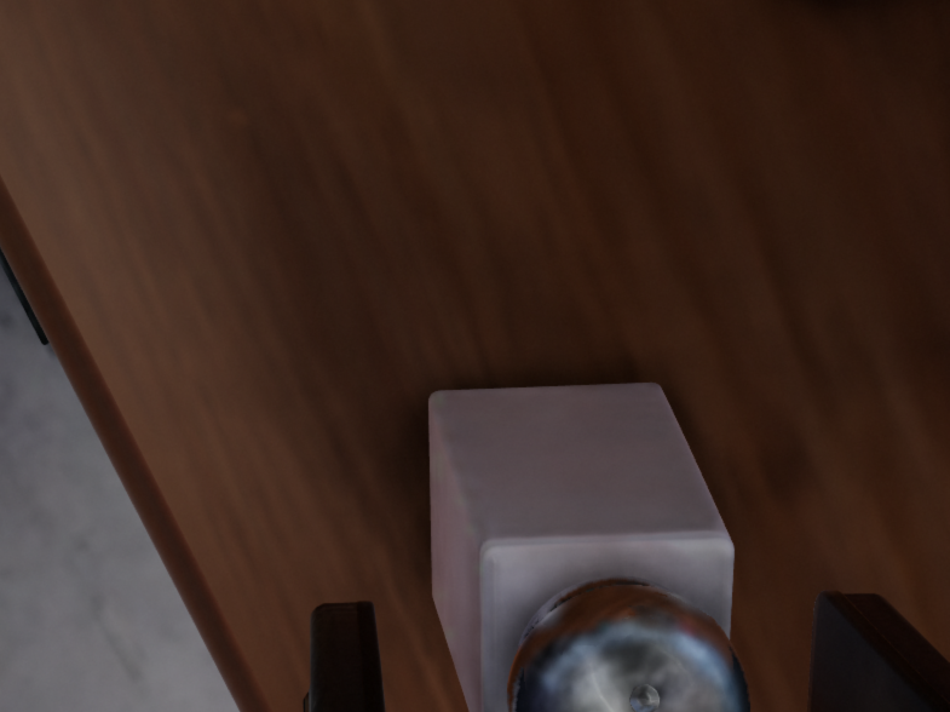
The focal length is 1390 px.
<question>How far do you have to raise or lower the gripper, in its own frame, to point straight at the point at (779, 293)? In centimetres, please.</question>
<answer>3.7cm up.</answer>
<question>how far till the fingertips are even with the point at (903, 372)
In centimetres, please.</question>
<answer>5.0cm forward.</answer>
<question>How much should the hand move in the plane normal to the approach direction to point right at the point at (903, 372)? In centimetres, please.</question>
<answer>Go 5.6cm to the right and 2.5cm up.</answer>
